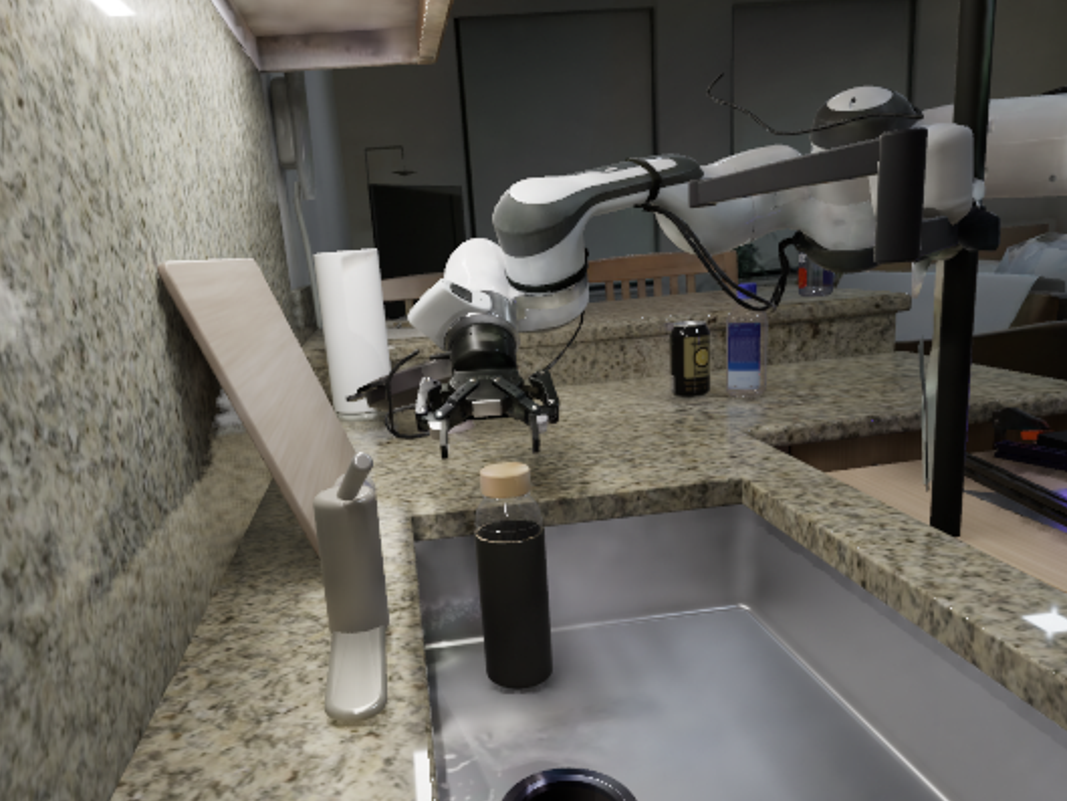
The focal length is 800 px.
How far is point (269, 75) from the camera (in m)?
1.69
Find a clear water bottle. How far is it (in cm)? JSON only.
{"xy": [749, 384], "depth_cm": 130.9}
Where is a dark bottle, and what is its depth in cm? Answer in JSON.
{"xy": [519, 624], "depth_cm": 80.6}
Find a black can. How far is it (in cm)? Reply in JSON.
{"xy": [682, 339], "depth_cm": 131.6}
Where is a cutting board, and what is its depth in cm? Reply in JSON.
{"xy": [295, 461], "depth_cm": 75.4}
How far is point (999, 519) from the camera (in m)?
0.84
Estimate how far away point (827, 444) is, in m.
1.18
